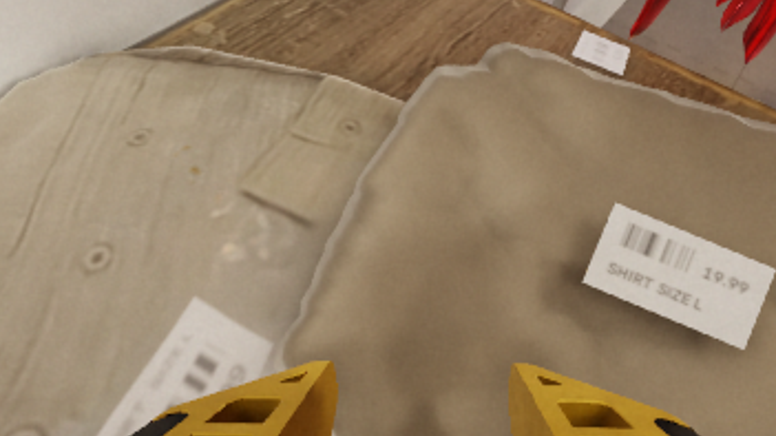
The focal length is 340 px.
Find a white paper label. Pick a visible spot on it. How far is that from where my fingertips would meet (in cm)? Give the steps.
Where the fingertips would meet: pixel (422, 375), depth ≈ 9.3 cm
White paper label: pixel (604, 56), depth ≈ 25.4 cm
Forward = object depth - fingertip depth = 25.4 - 9.3 = 16.1 cm
Right of the fingertips ≈ 13.8 cm
Down from the fingertips ≈ -18.7 cm
Total distance = sqrt(forward^2 + right^2 + down^2) = sqrt(16.1^2 + 13.8^2 + (-18.7)^2) = 28.3 cm
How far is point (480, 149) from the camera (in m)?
0.184
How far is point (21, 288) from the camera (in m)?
0.142
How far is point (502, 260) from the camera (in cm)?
16.0
